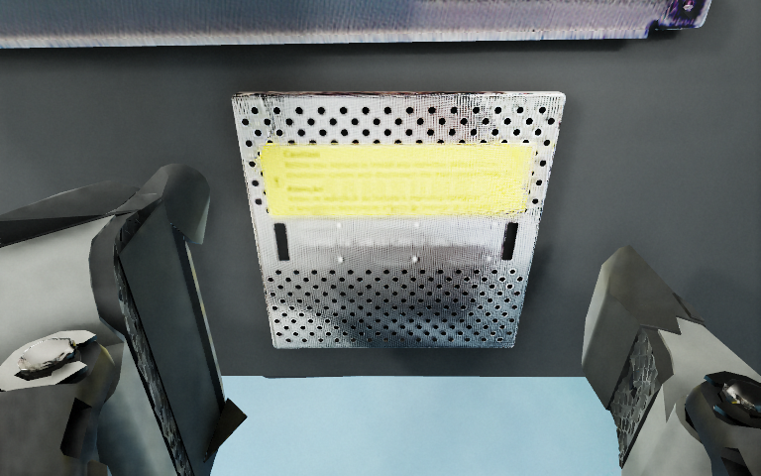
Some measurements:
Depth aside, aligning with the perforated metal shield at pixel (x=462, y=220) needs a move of 1.6 centimetres to the right and 0.7 centimetres up.
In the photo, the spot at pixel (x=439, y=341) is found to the right of the gripper.
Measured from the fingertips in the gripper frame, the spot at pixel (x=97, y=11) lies 6.4 centimetres to the left, 5.6 centimetres up and 0.8 centimetres forward.
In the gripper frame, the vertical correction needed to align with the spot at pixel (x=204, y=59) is 4.7 centimetres up.
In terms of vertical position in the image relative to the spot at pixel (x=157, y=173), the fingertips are further down.
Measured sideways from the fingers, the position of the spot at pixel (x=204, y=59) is 4.7 centimetres to the left.
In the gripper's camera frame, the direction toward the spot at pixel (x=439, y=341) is down.
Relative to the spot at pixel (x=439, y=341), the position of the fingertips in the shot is higher.
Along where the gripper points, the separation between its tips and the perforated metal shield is 1.1 centimetres.
